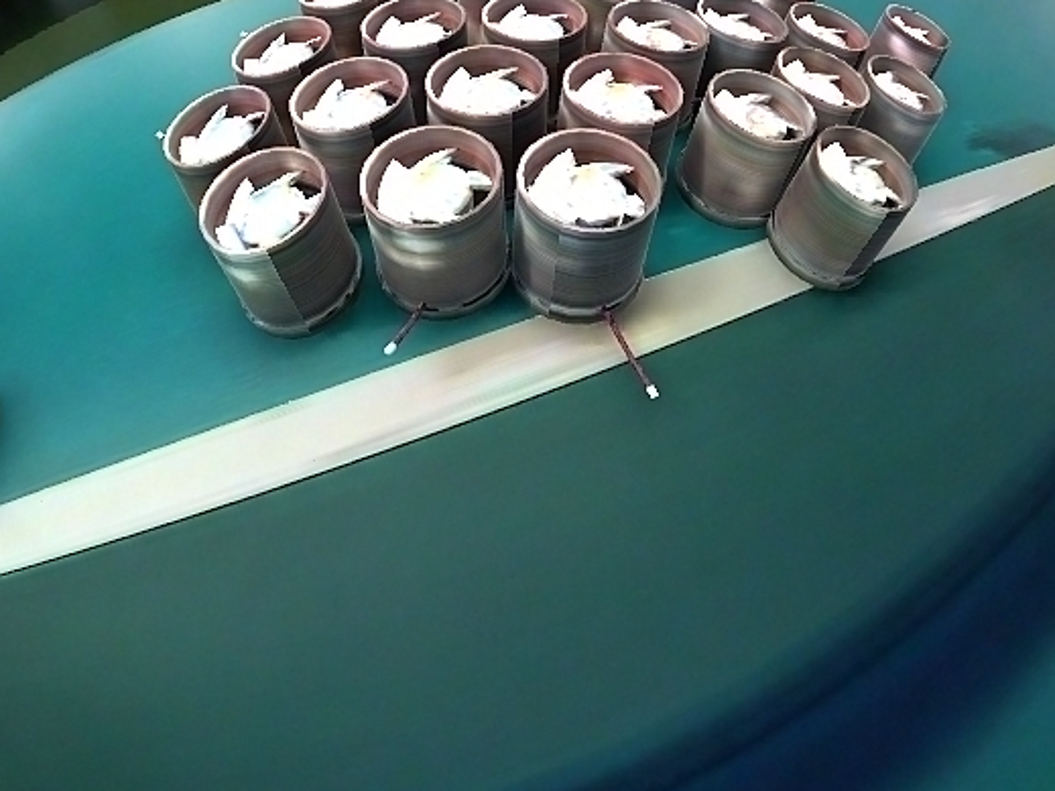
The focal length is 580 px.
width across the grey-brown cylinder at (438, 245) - 5.5 centimetres
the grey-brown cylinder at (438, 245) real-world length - 8.4 centimetres
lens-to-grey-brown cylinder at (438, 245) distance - 21.1 centimetres
